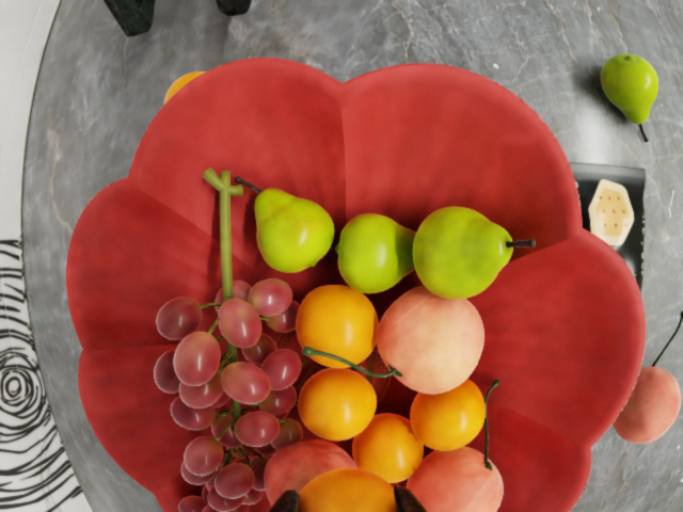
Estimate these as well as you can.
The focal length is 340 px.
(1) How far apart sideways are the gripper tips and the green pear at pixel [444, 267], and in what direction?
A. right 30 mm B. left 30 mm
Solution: A. right 30 mm
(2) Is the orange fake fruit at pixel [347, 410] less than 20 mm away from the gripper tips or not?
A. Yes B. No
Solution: B. No
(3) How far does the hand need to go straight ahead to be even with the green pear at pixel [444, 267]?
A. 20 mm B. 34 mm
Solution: B. 34 mm
